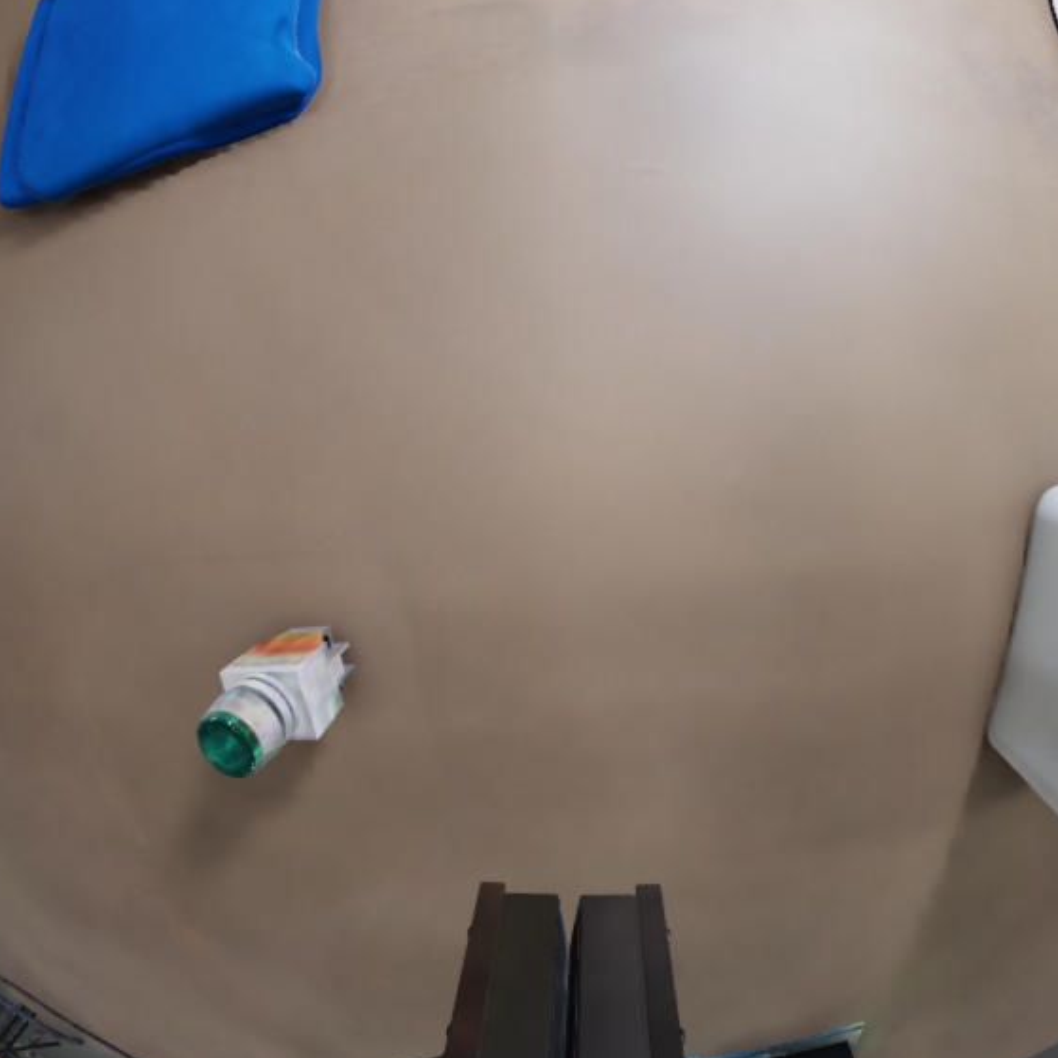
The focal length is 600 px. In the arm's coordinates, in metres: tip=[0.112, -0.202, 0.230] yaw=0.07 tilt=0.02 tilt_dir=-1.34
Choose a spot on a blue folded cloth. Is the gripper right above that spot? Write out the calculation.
Blue folded cloth: at (180, 48)
Spot straight below the gripper: (578, 648)
Gap right in the image ≈ -0.178 m
Gap up in the image ≈ 0.271 m
Image right, in the arm's axes = (cos(yaw), sin(yaw)) = (cos(0.07), sin(0.07)) = (0.998, 0.070)
Image up, in the arm's axes = (-sin(yaw), cos(yaw)) = (-0.070, 0.998)
Move = gap right × image right + gap up × image up = -0.178 × (0.998, 0.070) + 0.271 × (-0.070, 0.998) = (-0.197, 0.258) m
New position = tip + move = (0.112, -0.202) + (-0.197, 0.258) = (-0.085, 0.056) m
Distance to move = √((-0.197)² + 0.258²) = 0.325 m
Lined up (within 0.02 m)? 0.325 ≥ 0.02, so no
